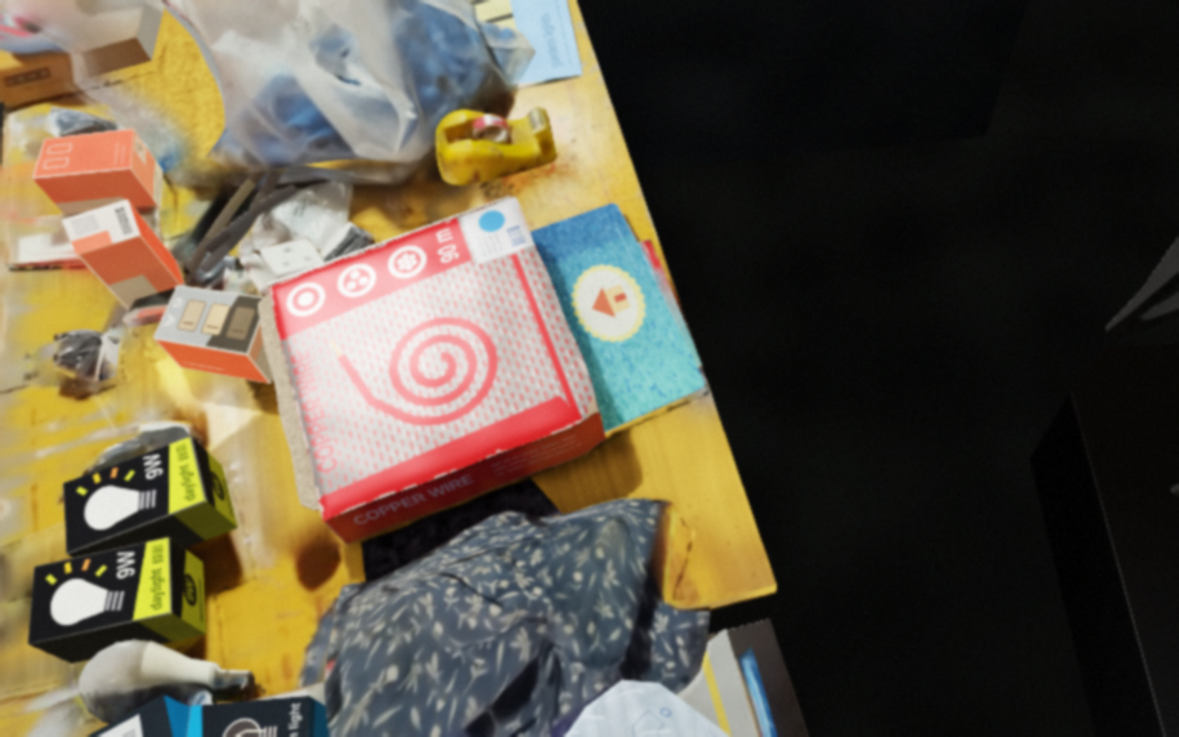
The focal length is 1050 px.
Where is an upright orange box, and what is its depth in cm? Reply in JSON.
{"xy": [102, 229], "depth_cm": 87.6}
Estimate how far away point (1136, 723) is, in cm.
120.9
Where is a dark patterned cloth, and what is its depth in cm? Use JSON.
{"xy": [473, 642], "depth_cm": 69.3}
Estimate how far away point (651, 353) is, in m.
0.858
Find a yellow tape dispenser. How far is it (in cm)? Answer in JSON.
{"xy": [467, 149], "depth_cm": 93.1}
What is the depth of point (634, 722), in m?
0.698
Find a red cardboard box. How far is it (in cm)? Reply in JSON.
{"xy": [501, 396], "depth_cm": 79.4}
